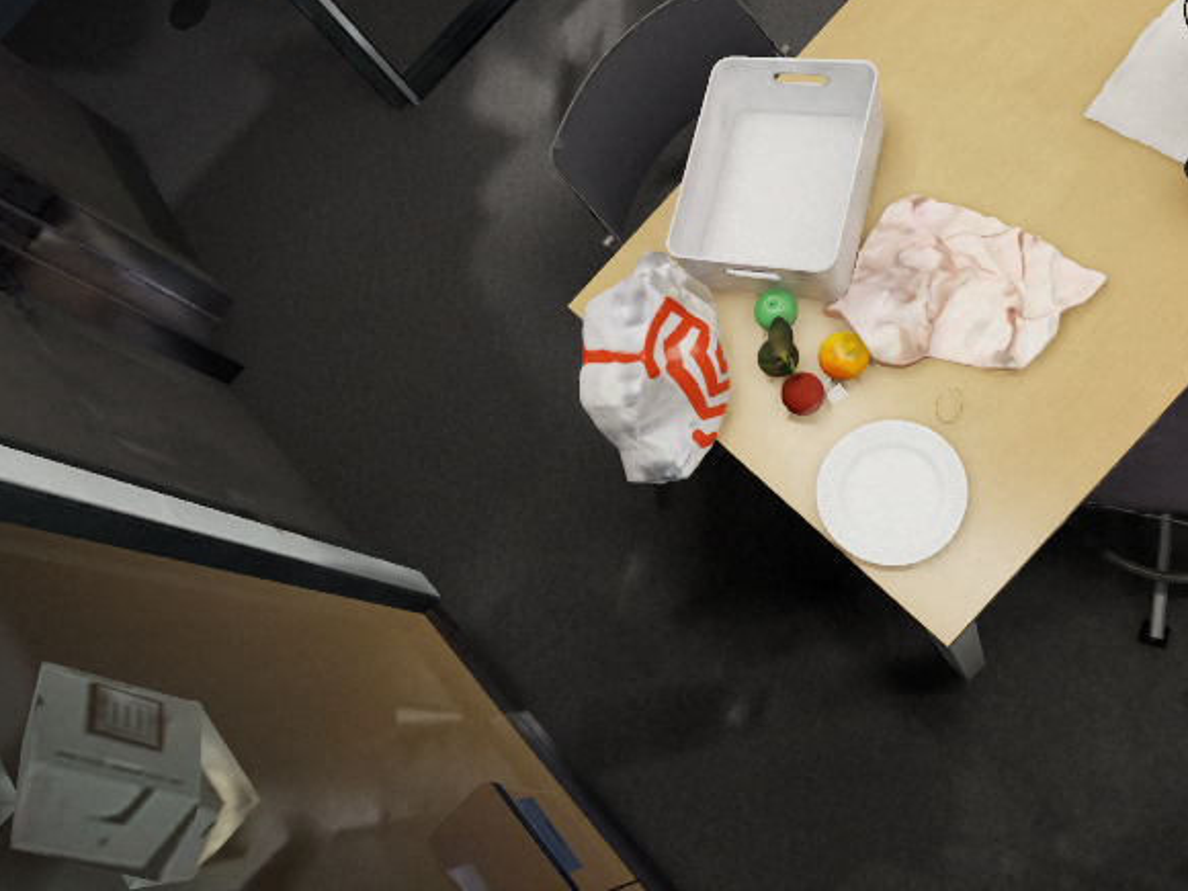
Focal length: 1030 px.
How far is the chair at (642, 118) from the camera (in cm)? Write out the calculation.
True span: about 47.0 cm
Edges: (575, 192), (745, 6)
Span in pixels = sqrt((745 - 575)^2 + (192 - 6)^2) = 252 px
Depth = focal length * true span / span in pixels = 1030 * 47.0 / 252 = 192.1 cm
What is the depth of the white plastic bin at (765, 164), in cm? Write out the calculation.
True span: about 41.0 cm
Edges: (751, 292), (803, 59)
Span in pixels = sqrt((803 - 751)^2 + (292 - 59)^2) = 239 px
Depth = focal length * true span / span in pixels = 1030 * 41.0 / 239 = 176.7 cm
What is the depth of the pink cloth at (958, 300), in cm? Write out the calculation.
True span: about 34.3 cm
Edges: (863, 245), (1044, 350)
Span in pixels = sqrt((1044 - 863)^2 + (350 - 245)^2) = 209 px
Depth = focal length * true span / span in pixels = 1030 * 34.3 / 209 = 169.0 cm
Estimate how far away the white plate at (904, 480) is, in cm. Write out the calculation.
True span: about 23.0 cm
Edges: (817, 492), (966, 492)
Span in pixels = 966 - 817 = 149 px
Depth = focal length * true span / span in pixels = 1030 * 23.0 / 149 = 159.0 cm
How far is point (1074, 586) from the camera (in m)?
2.447
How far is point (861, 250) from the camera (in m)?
1.766
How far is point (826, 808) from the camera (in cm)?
247.3
